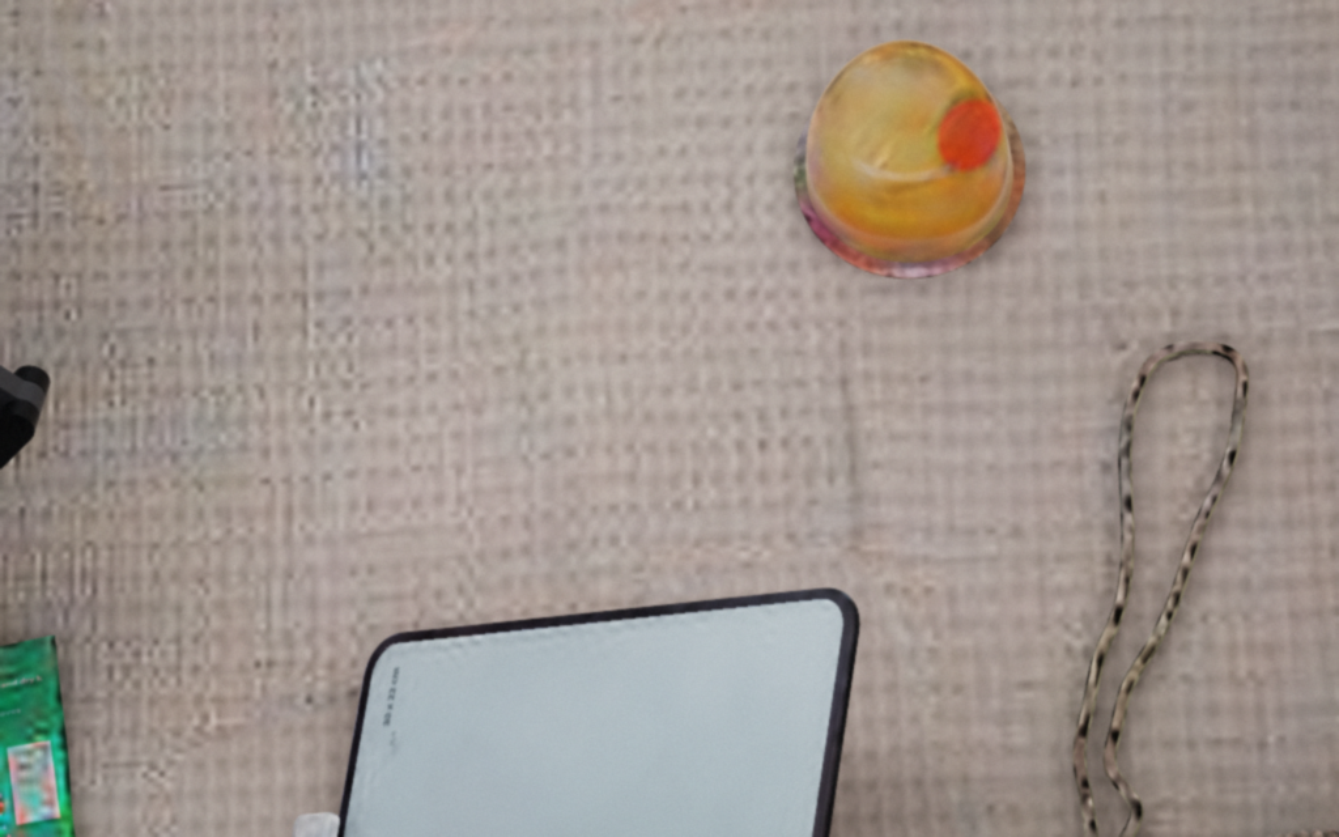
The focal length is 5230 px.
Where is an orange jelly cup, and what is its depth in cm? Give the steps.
Position in the image: (893, 181)
Edges: (827, 86), (989, 248)
Size in the image = sqrt((989 - 827)**2 + (248 - 86)**2) = 229 px
True size ~ 8.4 cm
Depth = focal length * true size / size in the image = 5230 * 8.4 / 229 = 191.8 cm
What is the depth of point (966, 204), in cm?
183.6
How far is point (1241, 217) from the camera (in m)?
1.871
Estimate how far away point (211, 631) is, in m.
1.844
